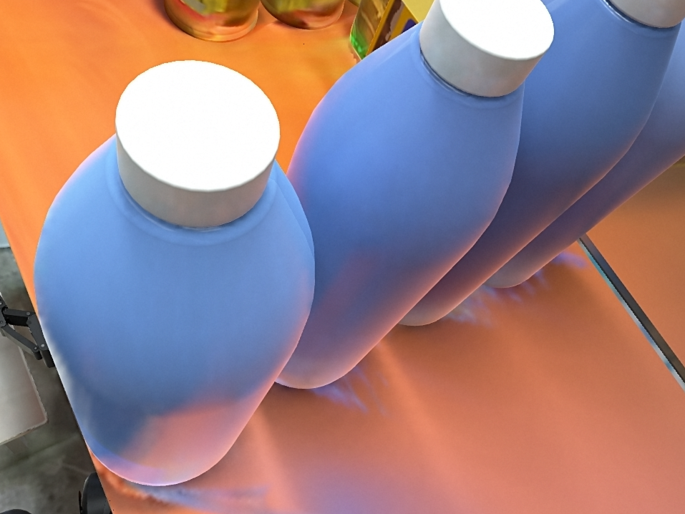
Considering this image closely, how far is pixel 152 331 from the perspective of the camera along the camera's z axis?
163 millimetres

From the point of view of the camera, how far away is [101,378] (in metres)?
0.181

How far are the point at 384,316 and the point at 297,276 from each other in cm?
11.7

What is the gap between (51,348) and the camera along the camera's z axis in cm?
19.4

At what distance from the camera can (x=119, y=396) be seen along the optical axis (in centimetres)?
18.6

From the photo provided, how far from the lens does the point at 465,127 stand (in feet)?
0.666

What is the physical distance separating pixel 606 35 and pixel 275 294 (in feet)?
0.557

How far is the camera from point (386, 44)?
0.221 m

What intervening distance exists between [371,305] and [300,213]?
0.101 metres

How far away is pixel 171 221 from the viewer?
146 millimetres

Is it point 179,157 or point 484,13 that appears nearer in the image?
point 179,157

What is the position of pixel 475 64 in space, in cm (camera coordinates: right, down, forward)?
(4.0, -5.7, 18.7)

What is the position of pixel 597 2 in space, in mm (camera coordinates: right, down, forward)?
(98, -98, 245)

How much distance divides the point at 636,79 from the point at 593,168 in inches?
1.73

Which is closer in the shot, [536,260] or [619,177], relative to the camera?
[619,177]

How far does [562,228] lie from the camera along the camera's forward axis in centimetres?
40.5
